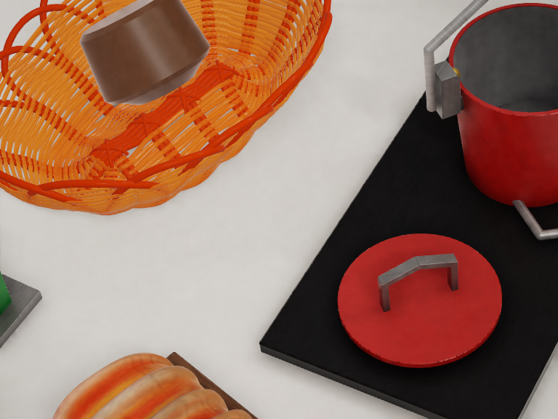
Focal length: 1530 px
| distance from camera to the brown cylinder at (166, 52) (inches) | 26.6 |
| the red pail at (519, 134) distance from viewpoint (inches) | 23.9 |
| deeper of the surface at (280, 141) and the surface at (409, 417) | surface at (280, 141) |
| the red lid at (410, 305) observed depth (inches) | 24.1 |
